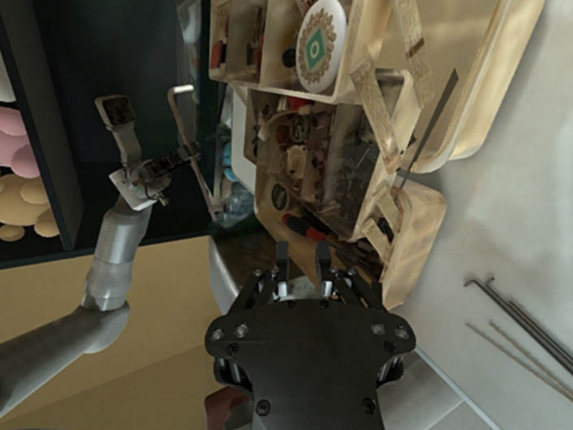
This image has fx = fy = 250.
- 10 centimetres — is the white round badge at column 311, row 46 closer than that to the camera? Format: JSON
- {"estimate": false}
